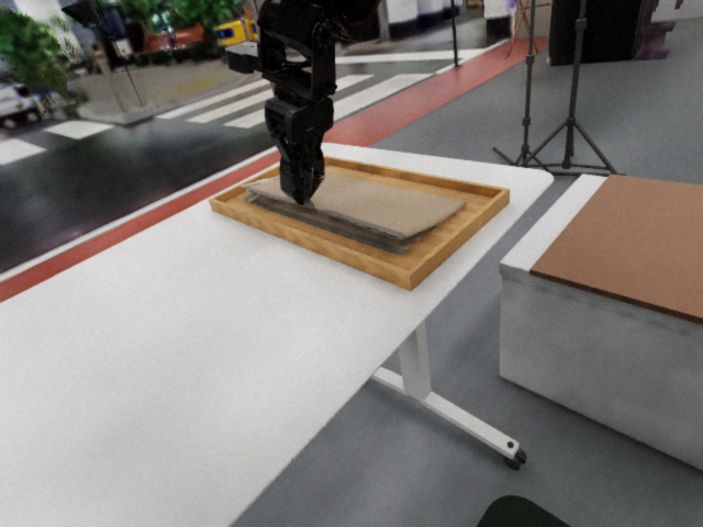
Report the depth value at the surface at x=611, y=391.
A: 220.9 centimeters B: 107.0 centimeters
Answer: B
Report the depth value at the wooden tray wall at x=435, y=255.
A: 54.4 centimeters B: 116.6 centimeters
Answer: A
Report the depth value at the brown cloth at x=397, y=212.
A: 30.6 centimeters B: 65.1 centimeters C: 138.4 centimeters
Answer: B
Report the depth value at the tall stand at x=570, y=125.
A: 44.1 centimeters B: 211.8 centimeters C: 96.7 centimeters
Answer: B
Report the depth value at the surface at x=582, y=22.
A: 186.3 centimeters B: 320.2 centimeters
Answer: A
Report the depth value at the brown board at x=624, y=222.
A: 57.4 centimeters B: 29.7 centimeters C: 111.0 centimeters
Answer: C
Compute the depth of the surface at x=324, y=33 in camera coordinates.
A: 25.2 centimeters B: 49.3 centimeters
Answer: B
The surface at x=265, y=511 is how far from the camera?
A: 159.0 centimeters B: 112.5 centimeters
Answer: B
